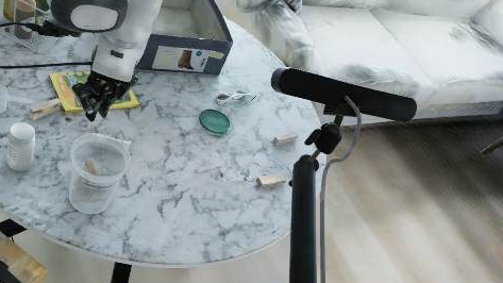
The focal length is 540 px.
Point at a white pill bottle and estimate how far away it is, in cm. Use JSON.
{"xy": [18, 154], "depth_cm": 109.5}
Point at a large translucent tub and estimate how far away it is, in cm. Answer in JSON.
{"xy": [112, 165], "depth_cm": 112.8}
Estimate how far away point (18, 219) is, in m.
1.069
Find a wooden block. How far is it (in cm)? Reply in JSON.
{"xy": [280, 180], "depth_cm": 135.2}
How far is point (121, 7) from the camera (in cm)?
79.1
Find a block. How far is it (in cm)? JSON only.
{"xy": [47, 105], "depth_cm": 124.1}
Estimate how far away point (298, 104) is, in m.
1.602
